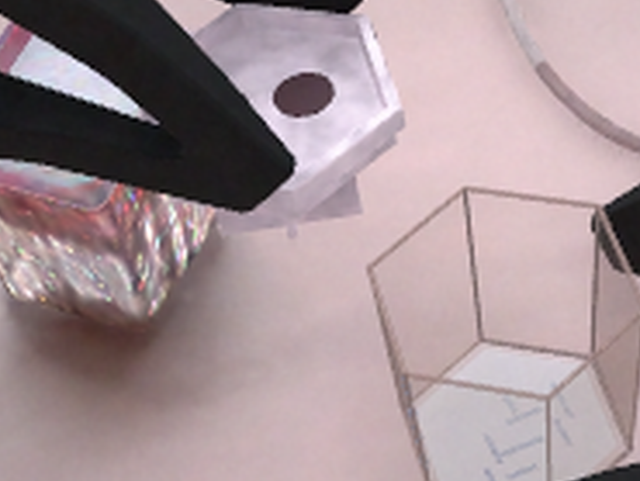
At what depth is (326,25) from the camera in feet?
0.905

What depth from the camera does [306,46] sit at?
0.276 metres

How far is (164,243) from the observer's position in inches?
13.19

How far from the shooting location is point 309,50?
0.275 m

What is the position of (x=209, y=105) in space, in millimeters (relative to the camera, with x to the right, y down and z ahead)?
(-15, -18, 233)

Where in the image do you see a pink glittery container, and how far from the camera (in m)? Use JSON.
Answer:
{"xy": [70, 243], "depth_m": 0.322}

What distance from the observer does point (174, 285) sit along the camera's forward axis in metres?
0.345

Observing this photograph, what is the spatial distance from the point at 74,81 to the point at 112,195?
0.030 m

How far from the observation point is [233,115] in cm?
23.6

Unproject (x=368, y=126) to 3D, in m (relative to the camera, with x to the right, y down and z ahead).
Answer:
(0.007, -0.017, 0.257)

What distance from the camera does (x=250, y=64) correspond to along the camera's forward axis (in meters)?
0.275

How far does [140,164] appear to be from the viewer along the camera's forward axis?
0.247m
